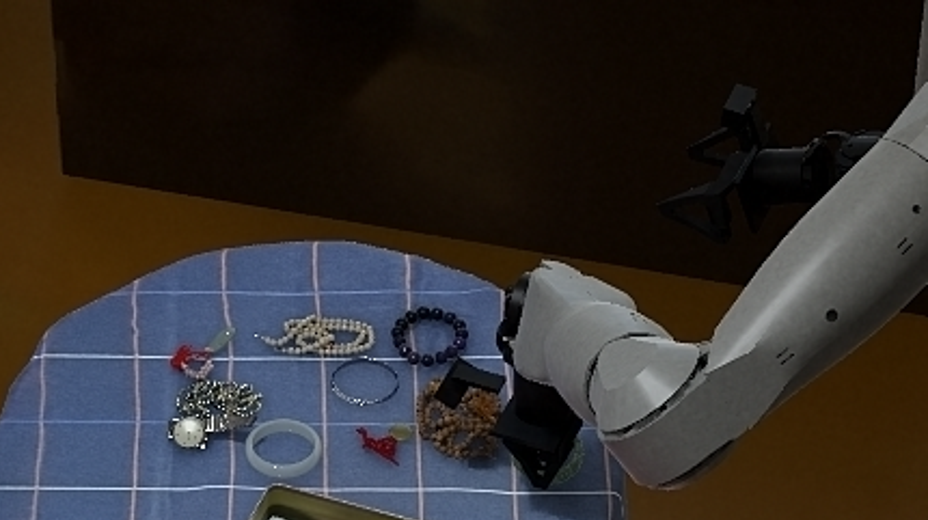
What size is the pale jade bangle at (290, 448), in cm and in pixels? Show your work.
Actual span ≈ 7.5 cm
Edge pixels: (244, 448), (321, 448)
Apparent span = 321 − 244 = 77 px
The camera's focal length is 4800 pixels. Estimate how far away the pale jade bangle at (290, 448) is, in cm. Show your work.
Distance from the camera = focal length × actual span ÷ apparent span = 4800 × 7.5 ÷ 77 = 467.5 cm
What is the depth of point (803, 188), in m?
4.856
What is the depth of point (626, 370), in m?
4.041
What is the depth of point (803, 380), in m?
4.014
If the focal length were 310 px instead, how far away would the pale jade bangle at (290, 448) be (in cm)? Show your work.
Distance from the camera = focal length × actual span ÷ apparent span = 310 × 7.5 ÷ 77 = 30.2 cm
